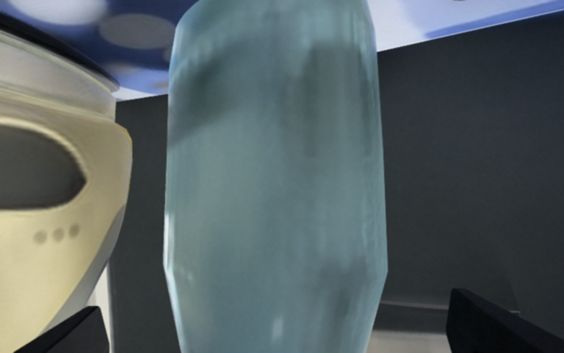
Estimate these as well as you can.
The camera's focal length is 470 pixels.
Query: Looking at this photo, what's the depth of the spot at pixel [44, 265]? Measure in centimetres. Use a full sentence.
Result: Measured from the camera, the spot at pixel [44, 265] is 16.0 cm away.
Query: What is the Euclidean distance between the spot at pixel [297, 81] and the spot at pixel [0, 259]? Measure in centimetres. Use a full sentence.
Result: distance from the spot at pixel [297, 81] to the spot at pixel [0, 259] is roughly 11.4 cm
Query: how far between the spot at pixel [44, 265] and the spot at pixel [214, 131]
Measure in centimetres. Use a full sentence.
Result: The segment joining the spot at pixel [44, 265] and the spot at pixel [214, 131] has a length of 9.1 cm.
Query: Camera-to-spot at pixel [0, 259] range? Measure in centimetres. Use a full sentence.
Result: The camera depth at the spot at pixel [0, 259] is 14.9 cm.
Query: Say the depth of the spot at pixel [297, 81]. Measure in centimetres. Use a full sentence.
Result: Measured from the camera, the spot at pixel [297, 81] is 10.1 cm away.
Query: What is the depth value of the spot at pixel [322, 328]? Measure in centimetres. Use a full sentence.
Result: The camera depth at the spot at pixel [322, 328] is 10.2 cm.
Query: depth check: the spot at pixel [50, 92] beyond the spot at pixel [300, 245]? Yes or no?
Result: Yes
